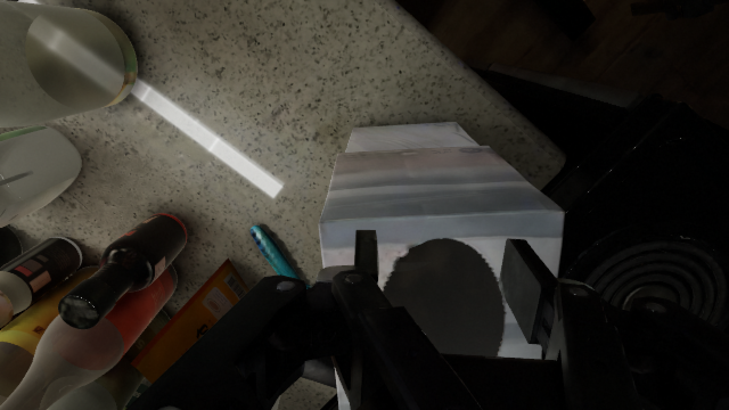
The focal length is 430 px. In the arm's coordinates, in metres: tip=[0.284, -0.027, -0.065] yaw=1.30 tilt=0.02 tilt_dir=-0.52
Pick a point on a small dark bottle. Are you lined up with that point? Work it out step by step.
Small dark bottle: pixel (124, 272)
Where the gripper would land: (428, 226)
Offset right in the image ≈ -0.238 m
Offset up in the image ≈ -0.123 m
Image right, in the arm's axes = (cos(yaw), sin(yaw)) = (cos(1.30), sin(1.30)) = (0.267, 0.964)
Image up, in the arm's axes = (-sin(yaw), cos(yaw)) = (-0.964, 0.267)
Move = offset right × image right + offset up × image up = -0.238 × (0.267, 0.964) + (-0.123) × (-0.964, 0.267) = (0.055, -0.262) m
New position = tip + move = (0.284, -0.027) + (0.055, -0.262) = (0.339, -0.289) m
Distance to move = √(0.055² + (-0.262)²) = 0.268 m
Lined up (within 0.02 m)? 0.268 ≥ 0.02, so no
